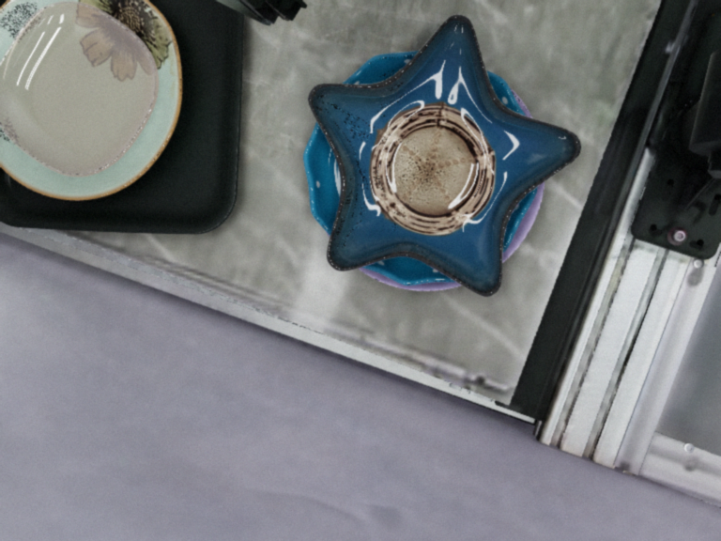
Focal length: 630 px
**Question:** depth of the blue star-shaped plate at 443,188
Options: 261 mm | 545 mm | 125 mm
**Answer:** 545 mm

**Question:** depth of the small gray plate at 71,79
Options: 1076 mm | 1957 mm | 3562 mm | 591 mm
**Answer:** 591 mm

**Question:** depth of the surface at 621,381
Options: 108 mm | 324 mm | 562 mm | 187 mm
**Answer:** 562 mm

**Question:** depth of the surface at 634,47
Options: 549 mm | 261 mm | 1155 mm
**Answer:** 549 mm

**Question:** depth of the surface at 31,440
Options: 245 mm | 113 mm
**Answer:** 245 mm

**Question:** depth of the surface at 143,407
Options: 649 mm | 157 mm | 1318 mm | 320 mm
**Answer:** 320 mm

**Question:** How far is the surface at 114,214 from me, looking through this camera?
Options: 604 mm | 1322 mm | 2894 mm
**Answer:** 604 mm

